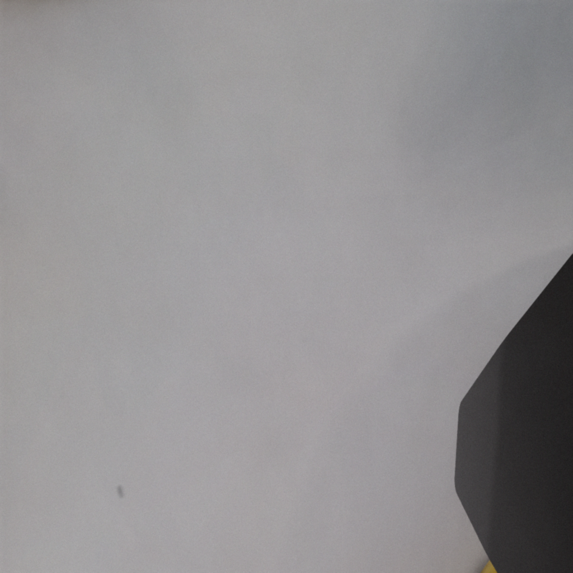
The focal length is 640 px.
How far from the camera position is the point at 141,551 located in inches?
7.26

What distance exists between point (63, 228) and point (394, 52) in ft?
0.39

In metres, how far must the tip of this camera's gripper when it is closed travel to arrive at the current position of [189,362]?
0.12

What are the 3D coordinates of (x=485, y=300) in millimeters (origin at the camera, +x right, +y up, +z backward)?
(60, -4, -193)

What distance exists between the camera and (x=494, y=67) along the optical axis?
0.674 ft

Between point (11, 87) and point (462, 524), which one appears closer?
point (462, 524)

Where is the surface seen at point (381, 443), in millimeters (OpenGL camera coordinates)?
(28, -46, -187)

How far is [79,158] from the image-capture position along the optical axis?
20.5cm

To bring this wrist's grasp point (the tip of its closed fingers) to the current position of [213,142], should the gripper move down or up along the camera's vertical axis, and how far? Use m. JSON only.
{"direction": "up", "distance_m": 0.065}

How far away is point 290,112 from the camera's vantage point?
20.5cm

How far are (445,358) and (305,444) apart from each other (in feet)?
0.16

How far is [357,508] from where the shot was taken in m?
0.18

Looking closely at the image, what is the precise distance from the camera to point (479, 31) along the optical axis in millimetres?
208

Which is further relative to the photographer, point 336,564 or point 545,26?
point 545,26

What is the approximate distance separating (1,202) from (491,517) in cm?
18.3

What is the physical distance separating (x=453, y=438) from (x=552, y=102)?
0.11 meters

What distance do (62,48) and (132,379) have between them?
4.38 inches

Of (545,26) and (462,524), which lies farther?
(545,26)

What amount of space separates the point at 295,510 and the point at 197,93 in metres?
0.13

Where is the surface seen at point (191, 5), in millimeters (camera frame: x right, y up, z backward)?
(-31, 93, -212)

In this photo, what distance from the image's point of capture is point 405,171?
0.658 ft

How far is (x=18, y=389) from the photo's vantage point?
0.19 meters

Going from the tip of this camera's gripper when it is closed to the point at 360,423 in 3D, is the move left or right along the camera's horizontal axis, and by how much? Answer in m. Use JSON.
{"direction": "right", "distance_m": 0.031}

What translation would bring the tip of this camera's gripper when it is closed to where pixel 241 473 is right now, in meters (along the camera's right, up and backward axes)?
(-0.003, -0.035, -0.107)

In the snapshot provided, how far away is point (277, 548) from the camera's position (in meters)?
0.18
